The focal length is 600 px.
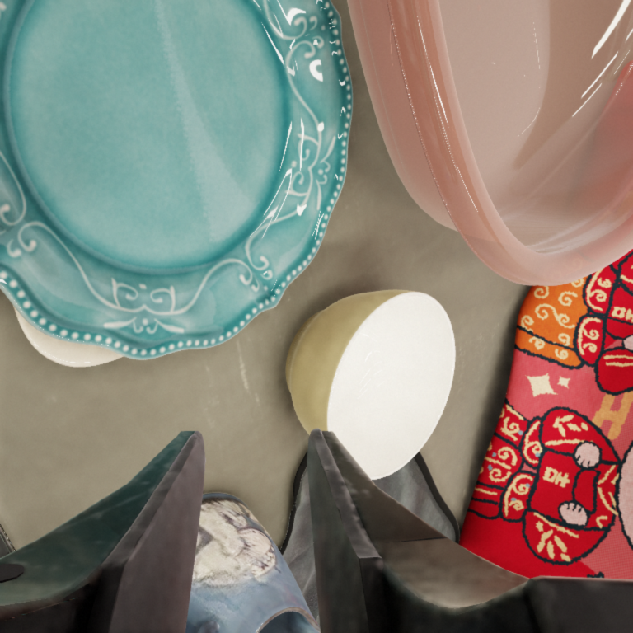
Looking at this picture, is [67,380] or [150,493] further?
[67,380]

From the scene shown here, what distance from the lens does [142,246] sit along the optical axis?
27.0 cm

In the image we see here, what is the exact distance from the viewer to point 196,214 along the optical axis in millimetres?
287

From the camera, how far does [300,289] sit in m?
0.385

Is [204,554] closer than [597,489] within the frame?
Yes

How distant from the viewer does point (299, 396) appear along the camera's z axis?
0.355 metres

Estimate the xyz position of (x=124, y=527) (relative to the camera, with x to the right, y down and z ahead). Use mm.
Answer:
(-27, 30, 86)

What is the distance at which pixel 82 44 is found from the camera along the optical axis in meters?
0.232

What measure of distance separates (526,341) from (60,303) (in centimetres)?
43.5

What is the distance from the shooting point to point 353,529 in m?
0.088

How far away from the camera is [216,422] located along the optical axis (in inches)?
14.30

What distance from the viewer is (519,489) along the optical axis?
55.4 cm

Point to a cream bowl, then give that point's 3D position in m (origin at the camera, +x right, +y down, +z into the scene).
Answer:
(386,344), at (0.050, 0.019, 0.426)

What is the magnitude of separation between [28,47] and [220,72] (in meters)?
0.086

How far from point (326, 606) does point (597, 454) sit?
487 millimetres

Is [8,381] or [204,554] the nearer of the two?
[8,381]

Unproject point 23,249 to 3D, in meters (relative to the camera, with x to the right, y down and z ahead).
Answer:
(-0.108, -0.025, 0.222)

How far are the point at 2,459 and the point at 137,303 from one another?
0.101 meters
